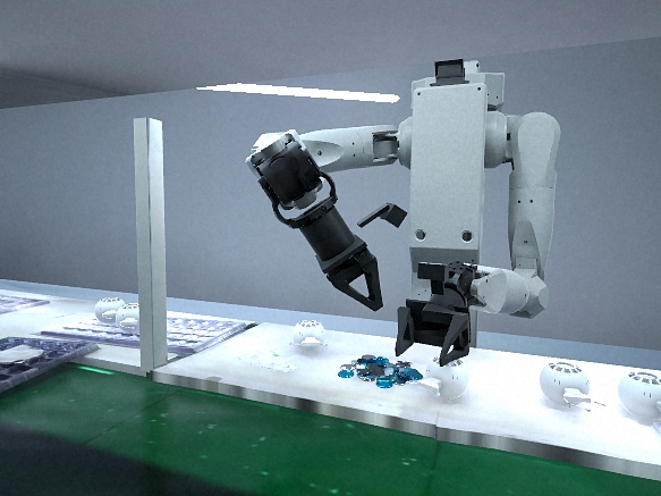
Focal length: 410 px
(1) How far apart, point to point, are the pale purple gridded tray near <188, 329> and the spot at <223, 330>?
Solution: around 0.081 m
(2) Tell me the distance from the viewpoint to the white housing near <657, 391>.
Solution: around 0.526 m
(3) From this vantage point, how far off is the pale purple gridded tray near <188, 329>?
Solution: around 0.931 m
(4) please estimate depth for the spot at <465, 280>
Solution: around 0.723 m
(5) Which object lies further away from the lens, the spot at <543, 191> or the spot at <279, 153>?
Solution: the spot at <543, 191>
